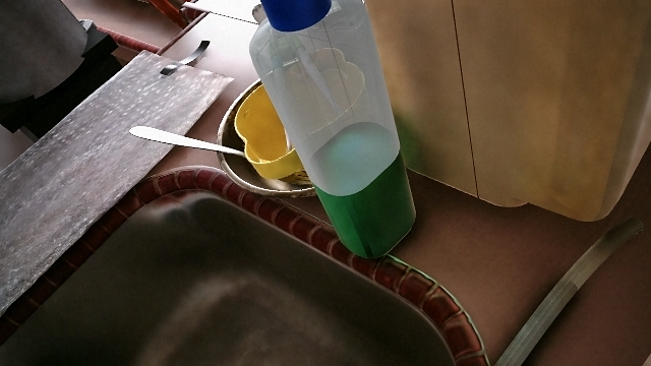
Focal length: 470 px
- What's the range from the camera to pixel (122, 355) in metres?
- Roughly 0.480 meters
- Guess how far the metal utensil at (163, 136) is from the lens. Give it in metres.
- Roughly 0.401 meters
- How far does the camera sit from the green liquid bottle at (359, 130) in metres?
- Roughly 0.240 meters
